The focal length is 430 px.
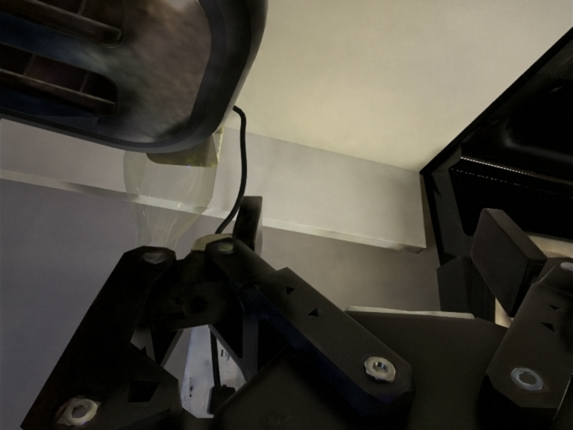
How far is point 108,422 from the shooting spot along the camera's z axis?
0.068 meters

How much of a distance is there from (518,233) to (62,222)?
1.415ft

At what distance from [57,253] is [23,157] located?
0.101 metres

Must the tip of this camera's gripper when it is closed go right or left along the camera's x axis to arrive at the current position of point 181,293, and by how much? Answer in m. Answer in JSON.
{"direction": "left", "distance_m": 0.059}

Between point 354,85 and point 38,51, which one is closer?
point 38,51

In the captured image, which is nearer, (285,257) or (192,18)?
(192,18)

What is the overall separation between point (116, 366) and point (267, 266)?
4.3cm

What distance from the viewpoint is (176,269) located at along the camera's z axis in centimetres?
11.4

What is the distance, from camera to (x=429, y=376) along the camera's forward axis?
82mm

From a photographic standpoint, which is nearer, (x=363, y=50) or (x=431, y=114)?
(x=363, y=50)

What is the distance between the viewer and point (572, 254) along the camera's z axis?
1.432 ft

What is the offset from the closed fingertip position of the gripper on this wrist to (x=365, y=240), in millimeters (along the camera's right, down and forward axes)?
(62, 31, 330)

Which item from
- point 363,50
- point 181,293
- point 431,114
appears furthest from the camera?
point 431,114

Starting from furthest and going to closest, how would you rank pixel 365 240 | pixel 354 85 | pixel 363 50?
pixel 365 240 → pixel 354 85 → pixel 363 50

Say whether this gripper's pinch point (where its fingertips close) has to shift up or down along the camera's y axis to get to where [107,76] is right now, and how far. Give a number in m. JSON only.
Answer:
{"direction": "up", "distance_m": 0.057}

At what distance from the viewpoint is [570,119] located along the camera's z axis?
0.454 m

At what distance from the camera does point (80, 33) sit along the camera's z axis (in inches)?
6.48

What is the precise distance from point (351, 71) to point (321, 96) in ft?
0.149

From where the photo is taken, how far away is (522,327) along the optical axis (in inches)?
3.41

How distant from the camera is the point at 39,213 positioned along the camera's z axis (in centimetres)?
43.9

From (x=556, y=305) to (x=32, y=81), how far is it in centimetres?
22.1

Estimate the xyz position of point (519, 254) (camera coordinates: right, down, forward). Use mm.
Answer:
(71, 12, 130)

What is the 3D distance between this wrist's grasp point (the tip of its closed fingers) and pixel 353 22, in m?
0.258

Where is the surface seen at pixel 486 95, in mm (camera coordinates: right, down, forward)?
(203, -122, 434)

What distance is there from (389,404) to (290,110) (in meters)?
0.430

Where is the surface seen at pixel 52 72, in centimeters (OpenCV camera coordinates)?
(-11.2, -6.8, 20.4)

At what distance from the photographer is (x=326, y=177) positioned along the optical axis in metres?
0.517
